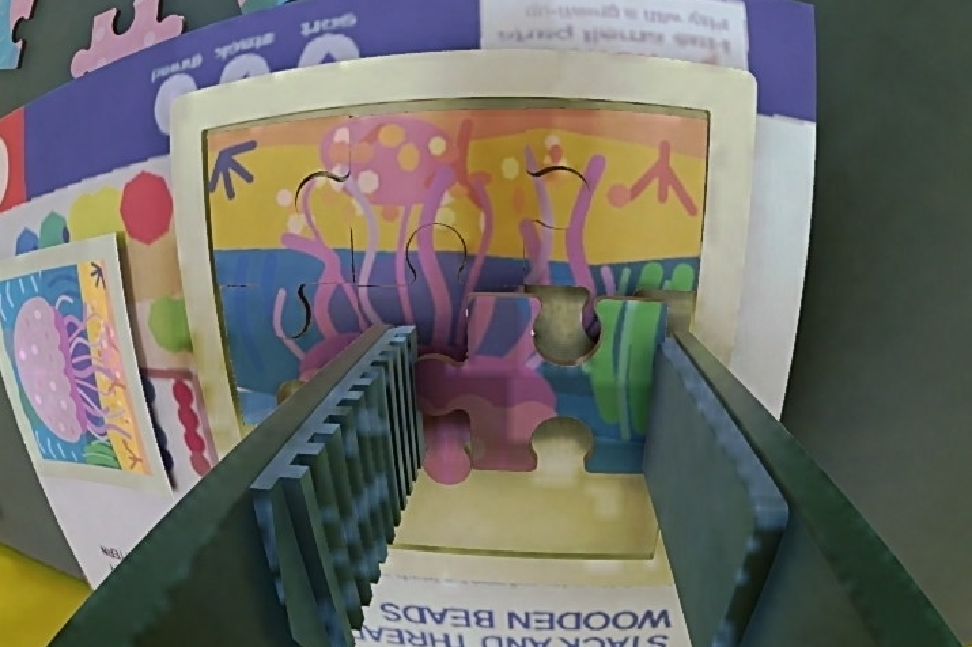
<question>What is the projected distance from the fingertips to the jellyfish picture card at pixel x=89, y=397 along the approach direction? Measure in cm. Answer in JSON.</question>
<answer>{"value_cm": 1.3}</answer>
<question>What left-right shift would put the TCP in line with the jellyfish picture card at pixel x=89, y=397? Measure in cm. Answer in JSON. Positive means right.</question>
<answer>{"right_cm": -11.7}</answer>
